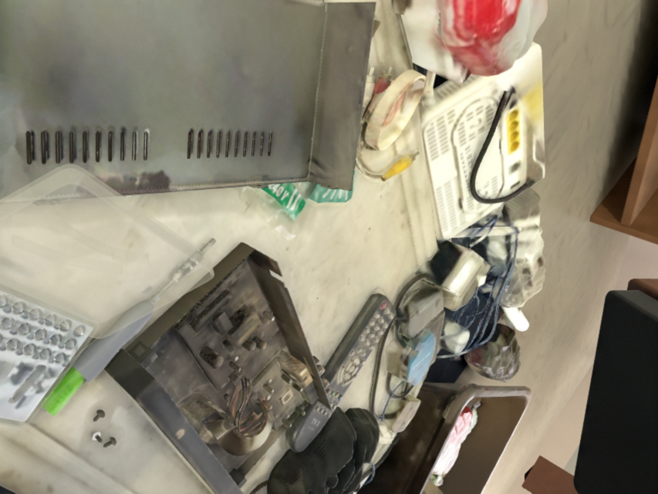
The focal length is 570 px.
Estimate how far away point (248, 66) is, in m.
0.36
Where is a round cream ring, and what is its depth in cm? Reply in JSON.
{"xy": [397, 102], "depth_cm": 48.1}
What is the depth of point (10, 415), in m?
0.33
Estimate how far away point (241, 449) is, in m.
0.52
